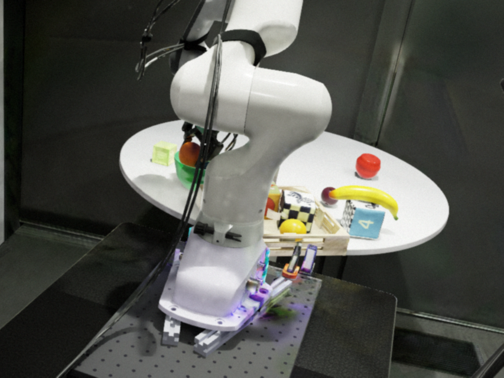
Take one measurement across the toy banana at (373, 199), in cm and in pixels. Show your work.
Actual size ≈ 15.7 cm
Opposite edges: (338, 188), (398, 208)
Apparent size = sqrt((398 - 338)^2 + (208 - 188)^2) = 63 px
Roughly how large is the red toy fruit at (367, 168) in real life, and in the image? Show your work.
Actual size ≈ 7.9 cm
Opposite edges: (367, 153), (367, 178)
Apparent size = 178 - 153 = 25 px
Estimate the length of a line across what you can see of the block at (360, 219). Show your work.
Actual size ≈ 10.4 cm
Opposite edges: (342, 215), (382, 224)
Apparent size = sqrt((382 - 342)^2 + (224 - 215)^2) = 41 px
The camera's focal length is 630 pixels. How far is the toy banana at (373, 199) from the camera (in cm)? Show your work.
Depth = focal length * actual size / apparent size = 630 * 15.7 / 63 = 157.0 cm
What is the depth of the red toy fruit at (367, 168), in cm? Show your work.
Depth = focal length * actual size / apparent size = 630 * 7.9 / 25 = 199.1 cm
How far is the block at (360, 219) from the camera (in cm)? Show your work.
Depth = focal length * actual size / apparent size = 630 * 10.4 / 41 = 159.8 cm
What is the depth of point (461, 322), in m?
2.62
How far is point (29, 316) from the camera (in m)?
1.04
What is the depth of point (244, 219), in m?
1.03
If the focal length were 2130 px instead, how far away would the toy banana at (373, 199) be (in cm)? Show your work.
Depth = focal length * actual size / apparent size = 2130 * 15.7 / 63 = 530.8 cm
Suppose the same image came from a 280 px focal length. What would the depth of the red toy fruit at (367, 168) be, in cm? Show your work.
Depth = focal length * actual size / apparent size = 280 * 7.9 / 25 = 88.5 cm
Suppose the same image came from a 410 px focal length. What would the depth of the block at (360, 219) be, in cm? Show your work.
Depth = focal length * actual size / apparent size = 410 * 10.4 / 41 = 104.0 cm
